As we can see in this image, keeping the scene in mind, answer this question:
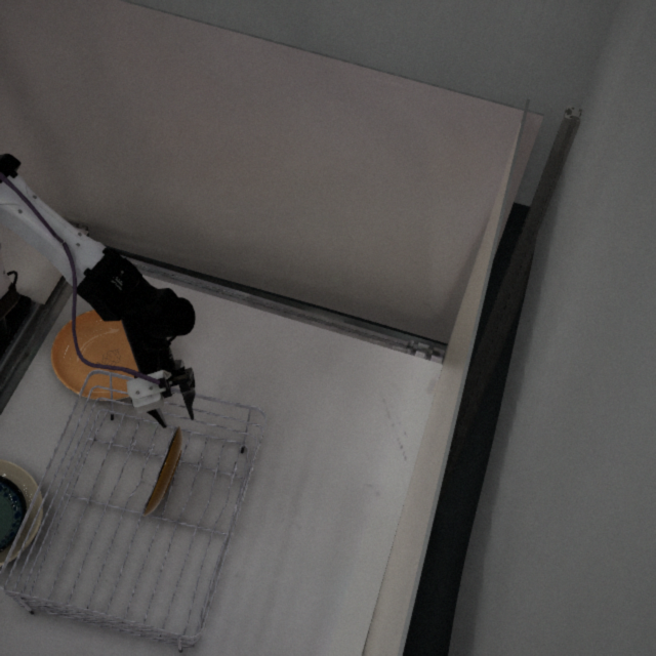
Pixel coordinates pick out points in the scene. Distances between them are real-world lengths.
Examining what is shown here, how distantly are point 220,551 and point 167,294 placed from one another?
40.8 centimetres

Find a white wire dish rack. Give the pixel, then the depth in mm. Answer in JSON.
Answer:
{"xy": [65, 609], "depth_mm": 1537}

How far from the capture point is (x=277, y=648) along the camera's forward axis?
1.617m

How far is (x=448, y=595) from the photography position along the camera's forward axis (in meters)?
2.526

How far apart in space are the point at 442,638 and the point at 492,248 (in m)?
1.328

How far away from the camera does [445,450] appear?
3.999 feet

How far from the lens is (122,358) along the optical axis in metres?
1.896

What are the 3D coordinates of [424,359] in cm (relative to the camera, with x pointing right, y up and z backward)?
(17.9, -5.8, -197.5)

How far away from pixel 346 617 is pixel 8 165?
33.43 inches

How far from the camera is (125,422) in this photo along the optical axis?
1827 mm

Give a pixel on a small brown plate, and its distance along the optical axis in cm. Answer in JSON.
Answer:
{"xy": [155, 499], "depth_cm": 162.8}

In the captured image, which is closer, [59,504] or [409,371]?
[59,504]

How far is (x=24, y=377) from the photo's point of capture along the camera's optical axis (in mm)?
1860

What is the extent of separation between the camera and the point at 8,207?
1.522m

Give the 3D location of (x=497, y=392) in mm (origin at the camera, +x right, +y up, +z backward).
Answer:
(460, -174, -2897)

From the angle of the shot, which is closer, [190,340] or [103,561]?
[103,561]

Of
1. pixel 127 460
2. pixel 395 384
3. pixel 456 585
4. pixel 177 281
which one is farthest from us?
pixel 456 585

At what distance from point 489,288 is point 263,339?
4.275 ft

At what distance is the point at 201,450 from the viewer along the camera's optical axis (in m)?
1.810
